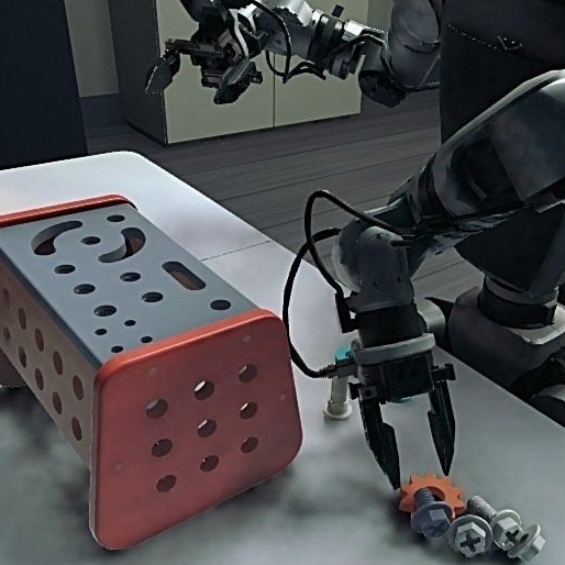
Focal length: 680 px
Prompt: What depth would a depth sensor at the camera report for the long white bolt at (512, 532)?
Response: 47.5 cm

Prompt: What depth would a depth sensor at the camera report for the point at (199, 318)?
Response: 48.6 cm

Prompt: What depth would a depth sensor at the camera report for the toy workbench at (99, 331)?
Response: 47.3 cm

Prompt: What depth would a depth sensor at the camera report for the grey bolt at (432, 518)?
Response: 48.5 cm

